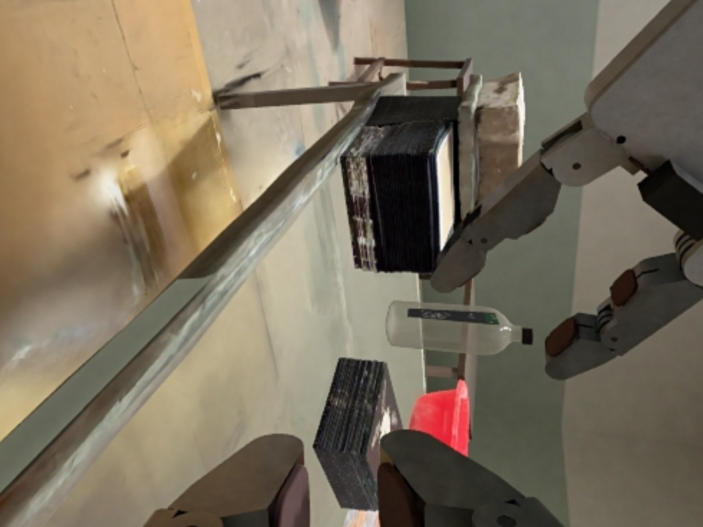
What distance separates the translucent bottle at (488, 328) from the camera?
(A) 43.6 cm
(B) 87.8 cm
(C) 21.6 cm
B
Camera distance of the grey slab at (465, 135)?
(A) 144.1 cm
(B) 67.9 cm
B
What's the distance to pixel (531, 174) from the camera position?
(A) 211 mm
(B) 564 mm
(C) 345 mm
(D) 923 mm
C
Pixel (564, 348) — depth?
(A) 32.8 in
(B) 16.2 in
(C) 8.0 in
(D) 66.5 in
B
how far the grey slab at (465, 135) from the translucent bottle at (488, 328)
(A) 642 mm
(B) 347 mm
B
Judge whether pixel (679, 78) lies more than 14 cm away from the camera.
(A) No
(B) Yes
B
